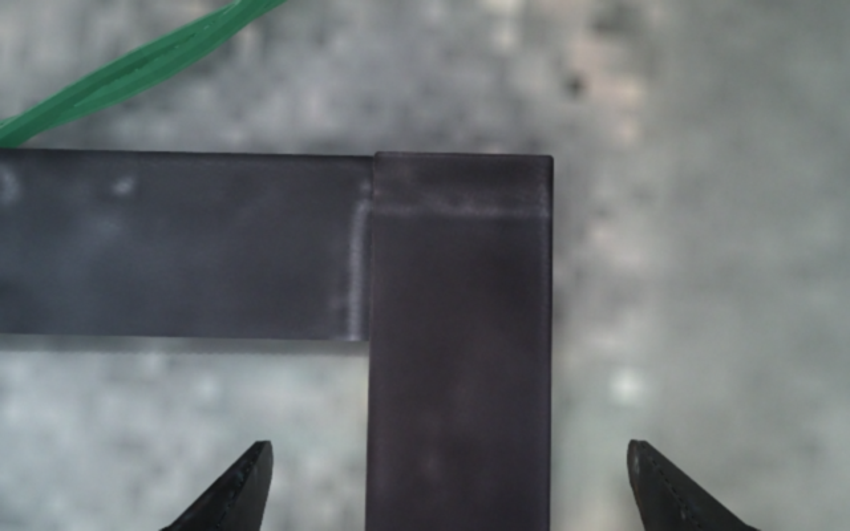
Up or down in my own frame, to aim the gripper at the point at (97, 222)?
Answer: For pointing at the point at (97, 222), the required vertical shift in the gripper's own frame is up.
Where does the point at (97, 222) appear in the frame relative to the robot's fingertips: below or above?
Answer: The point at (97, 222) appears above the robot's fingertips in the frame.
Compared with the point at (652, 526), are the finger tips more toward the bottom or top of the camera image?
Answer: The finger tips are closer to the top edge than the point at (652, 526).
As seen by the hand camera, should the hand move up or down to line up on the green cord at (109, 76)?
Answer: Up, toward the green cord at (109, 76).
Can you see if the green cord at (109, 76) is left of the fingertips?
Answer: yes
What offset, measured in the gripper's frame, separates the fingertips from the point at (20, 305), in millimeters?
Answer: 82 millimeters left, 18 millimeters up and 19 millimeters forward in the gripper frame.
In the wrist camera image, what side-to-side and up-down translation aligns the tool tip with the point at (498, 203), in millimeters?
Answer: 9 millimeters right and 38 millimeters up.
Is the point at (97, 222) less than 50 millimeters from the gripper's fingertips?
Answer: no
